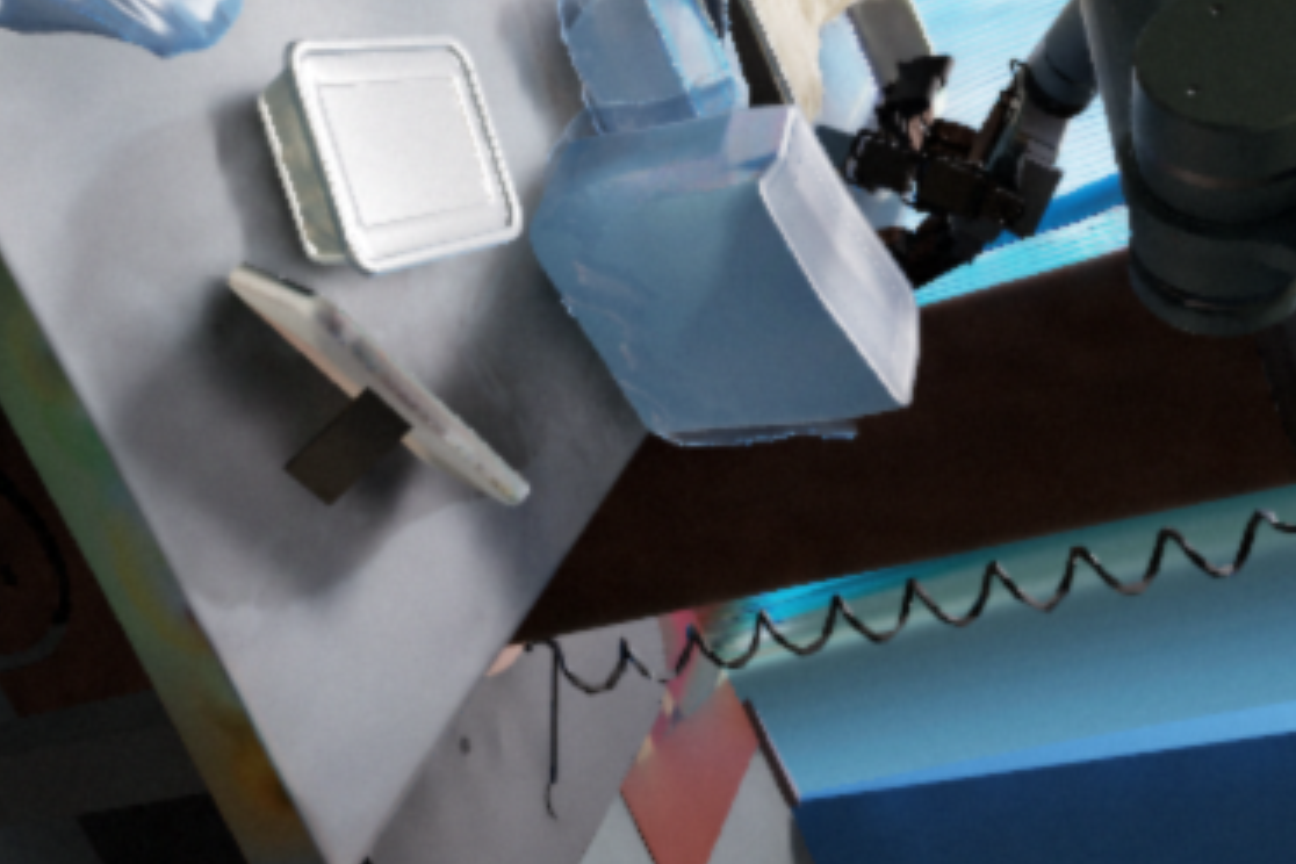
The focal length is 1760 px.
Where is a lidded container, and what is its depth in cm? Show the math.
Pixel: (287, 158)
Edges: (268, 87), (328, 264)
Apparent span = √((328 - 268)² + (264 - 87)²) = 187 px
Real span ≈ 7.8 cm
Distance from the camera = focal length · real span / apparent span = 1760 · 7.8 / 187 = 73.4 cm
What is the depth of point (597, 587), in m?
1.167
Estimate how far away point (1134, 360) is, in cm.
97.6
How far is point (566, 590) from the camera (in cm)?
117.7
